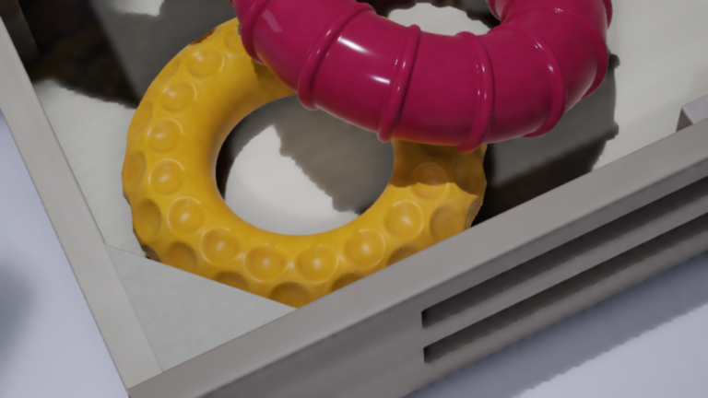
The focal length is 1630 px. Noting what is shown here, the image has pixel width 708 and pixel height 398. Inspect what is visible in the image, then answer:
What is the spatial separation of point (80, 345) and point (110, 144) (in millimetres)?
54

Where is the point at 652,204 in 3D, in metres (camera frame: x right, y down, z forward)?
(0.066, 0.001, 0.363)

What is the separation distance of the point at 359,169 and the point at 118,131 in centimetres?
6.3

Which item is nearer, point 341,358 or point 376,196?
point 341,358

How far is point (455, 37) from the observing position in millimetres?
367

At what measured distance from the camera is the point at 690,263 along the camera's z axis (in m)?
0.393

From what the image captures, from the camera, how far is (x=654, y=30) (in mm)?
421

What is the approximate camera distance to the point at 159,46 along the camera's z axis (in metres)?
0.427

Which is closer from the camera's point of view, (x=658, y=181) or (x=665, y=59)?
(x=658, y=181)

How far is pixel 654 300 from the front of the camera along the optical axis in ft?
1.278

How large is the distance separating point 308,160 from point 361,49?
5.7cm

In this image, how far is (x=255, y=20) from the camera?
370mm

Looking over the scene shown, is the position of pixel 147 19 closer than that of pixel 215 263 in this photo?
No

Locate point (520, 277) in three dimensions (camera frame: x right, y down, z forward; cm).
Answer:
(3.6, 1.7, 35.7)

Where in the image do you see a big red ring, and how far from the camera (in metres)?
(439, 87), 0.358 metres

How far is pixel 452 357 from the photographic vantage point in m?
0.375

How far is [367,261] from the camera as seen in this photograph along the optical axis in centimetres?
37.1

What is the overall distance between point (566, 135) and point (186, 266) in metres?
0.102
